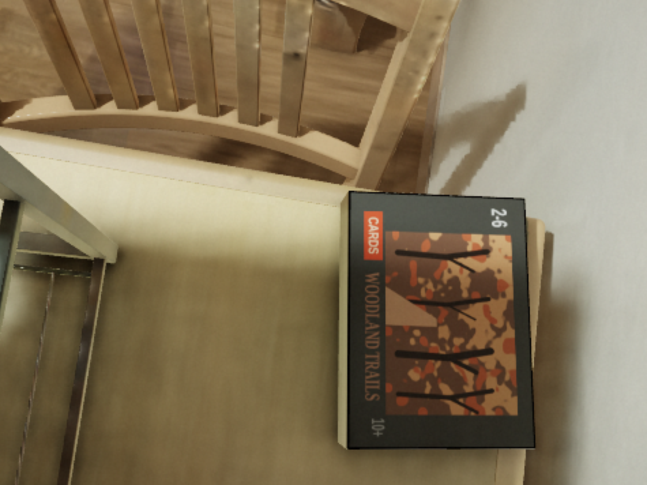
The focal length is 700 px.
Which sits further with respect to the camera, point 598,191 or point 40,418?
point 598,191

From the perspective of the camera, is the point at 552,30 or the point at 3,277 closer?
the point at 3,277

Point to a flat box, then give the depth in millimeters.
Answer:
(440, 254), 543 millimeters

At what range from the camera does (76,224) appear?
0.436 meters

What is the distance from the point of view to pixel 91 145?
58.4cm

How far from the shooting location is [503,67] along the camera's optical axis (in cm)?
94.3

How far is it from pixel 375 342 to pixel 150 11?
36.1 cm

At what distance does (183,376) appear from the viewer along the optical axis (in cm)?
55.7

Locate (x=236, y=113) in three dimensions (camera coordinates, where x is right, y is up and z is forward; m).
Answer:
(-0.101, 0.150, 0.820)

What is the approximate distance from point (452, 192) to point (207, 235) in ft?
2.001

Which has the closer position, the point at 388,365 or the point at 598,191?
the point at 388,365

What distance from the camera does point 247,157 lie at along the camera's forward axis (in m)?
1.374

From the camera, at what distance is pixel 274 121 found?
0.824 metres

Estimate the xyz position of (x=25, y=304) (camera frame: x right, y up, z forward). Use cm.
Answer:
(-23.1, -4.8, 55.5)

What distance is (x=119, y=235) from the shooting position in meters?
0.570

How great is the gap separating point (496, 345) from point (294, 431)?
172 millimetres

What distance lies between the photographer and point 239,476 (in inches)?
21.58

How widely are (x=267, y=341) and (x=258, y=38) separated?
0.932 feet
